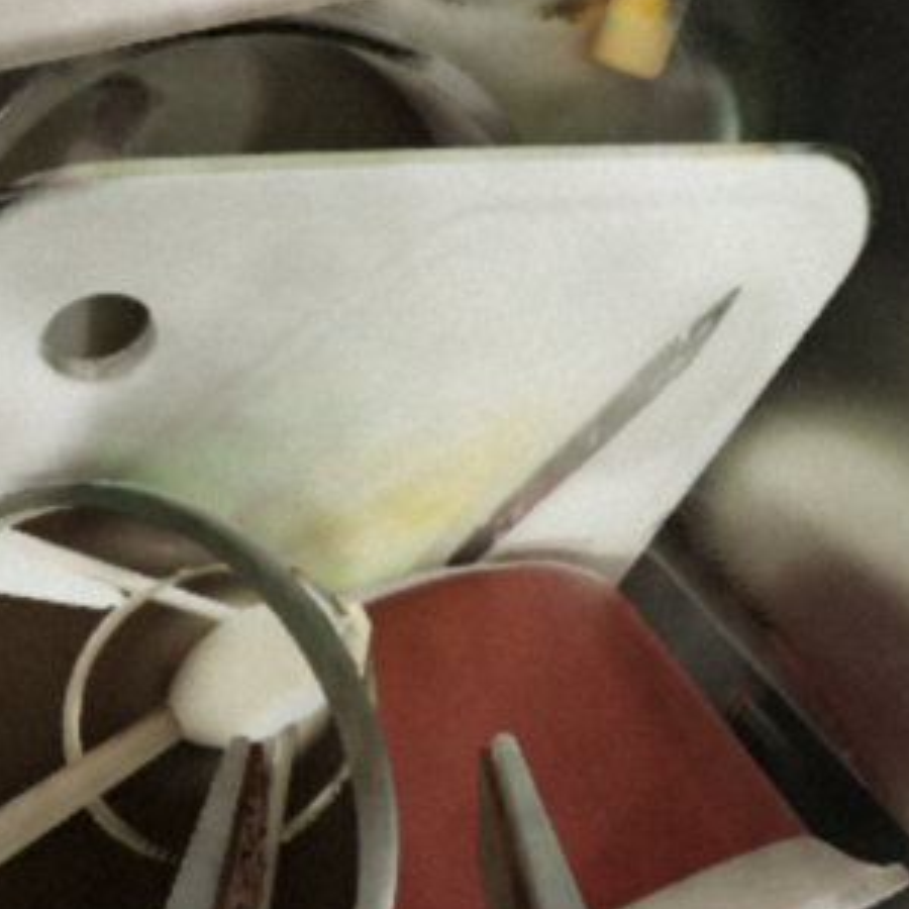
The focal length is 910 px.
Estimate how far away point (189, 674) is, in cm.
26.6
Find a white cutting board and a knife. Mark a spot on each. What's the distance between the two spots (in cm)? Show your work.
White cutting board: at (480, 277), depth ≈ 19.8 cm
Knife: at (522, 501), depth ≈ 27.9 cm
Offset in the image plane ≈ 6.1 cm
Depth offset = 27.9 - 19.8 = 8.1 cm
Total distance = √(offset in the image plane² + depth offset²) = √(6.1² + 8.1²) = 10.1 cm
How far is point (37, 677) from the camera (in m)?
0.232
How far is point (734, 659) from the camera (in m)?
0.451
